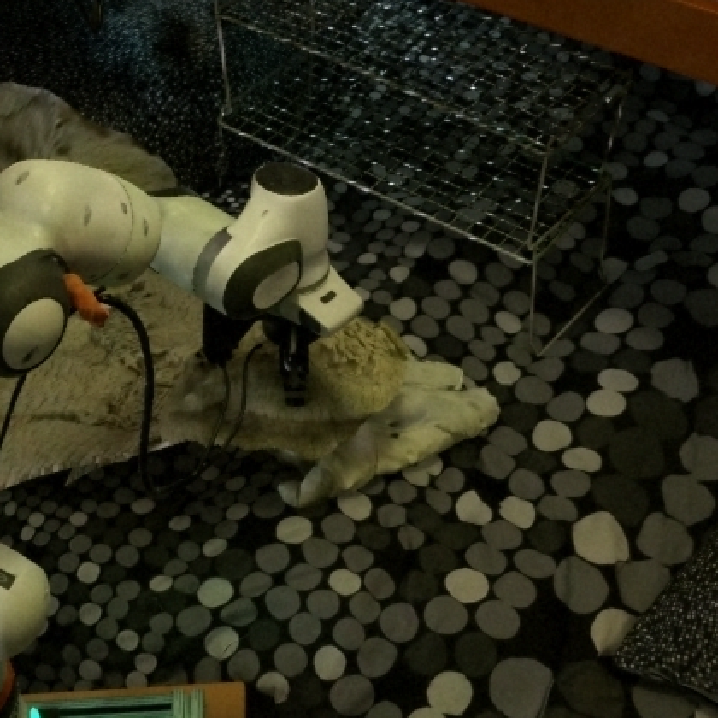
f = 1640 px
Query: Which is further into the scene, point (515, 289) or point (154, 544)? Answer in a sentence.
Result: I think point (515, 289).
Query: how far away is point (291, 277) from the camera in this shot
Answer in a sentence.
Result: I'd say 5.9 ft.
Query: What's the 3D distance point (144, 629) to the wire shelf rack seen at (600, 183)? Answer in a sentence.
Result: I'd say 3.0 ft.
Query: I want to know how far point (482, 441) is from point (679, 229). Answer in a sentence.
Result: The distance is about 1.9 ft.
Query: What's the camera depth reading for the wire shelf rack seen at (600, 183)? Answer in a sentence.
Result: Its depth is about 7.8 ft.
